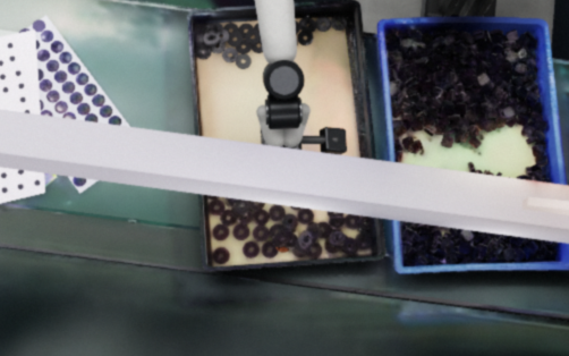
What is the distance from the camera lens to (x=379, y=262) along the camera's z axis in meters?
2.131

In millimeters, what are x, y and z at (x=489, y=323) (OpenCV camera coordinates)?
(355, 253, 2122)

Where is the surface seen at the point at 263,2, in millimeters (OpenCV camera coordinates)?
(-33, -273, 1881)

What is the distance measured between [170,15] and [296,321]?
0.603 metres

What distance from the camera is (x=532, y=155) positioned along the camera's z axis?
218.5cm

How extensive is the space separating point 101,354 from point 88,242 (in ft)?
0.642

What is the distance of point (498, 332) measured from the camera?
6.954 feet

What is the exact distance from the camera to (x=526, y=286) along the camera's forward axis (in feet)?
7.003

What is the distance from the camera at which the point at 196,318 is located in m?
2.099

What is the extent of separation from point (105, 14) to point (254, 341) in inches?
25.80

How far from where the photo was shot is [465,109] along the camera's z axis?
2.174 meters

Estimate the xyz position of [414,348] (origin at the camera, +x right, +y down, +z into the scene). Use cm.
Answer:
(22.4, 29.4, 210.7)

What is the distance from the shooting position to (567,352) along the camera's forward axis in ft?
6.950

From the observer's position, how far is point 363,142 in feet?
7.134

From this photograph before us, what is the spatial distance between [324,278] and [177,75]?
453mm

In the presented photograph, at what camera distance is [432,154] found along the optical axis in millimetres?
2176
